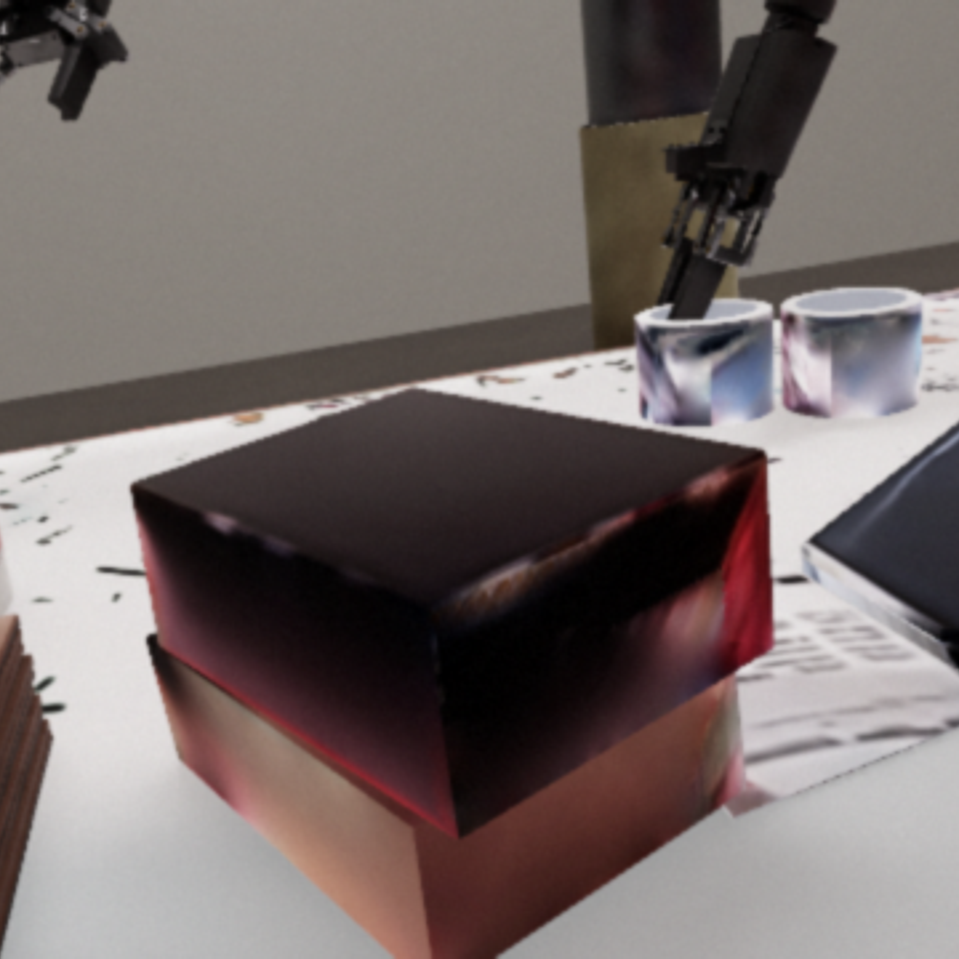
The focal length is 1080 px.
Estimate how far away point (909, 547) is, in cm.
54.8
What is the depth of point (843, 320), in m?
0.774
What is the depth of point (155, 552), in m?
0.425
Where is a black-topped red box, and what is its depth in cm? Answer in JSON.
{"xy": [640, 563], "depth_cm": 33.0}
